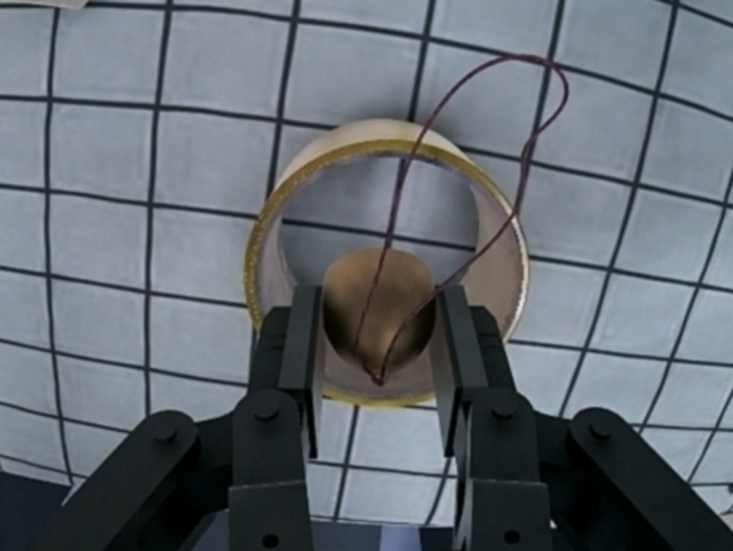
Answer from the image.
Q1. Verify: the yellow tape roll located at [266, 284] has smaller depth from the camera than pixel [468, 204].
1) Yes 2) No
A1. 1)

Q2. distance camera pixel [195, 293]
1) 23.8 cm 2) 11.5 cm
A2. 1)

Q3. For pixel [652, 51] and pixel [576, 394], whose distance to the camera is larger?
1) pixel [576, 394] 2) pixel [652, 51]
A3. 1)

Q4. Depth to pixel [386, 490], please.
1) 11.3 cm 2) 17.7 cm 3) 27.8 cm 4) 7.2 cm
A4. 3)

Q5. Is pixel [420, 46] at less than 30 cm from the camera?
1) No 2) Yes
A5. 2)

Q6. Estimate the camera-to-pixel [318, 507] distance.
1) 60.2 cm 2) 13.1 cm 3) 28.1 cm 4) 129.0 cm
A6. 3)

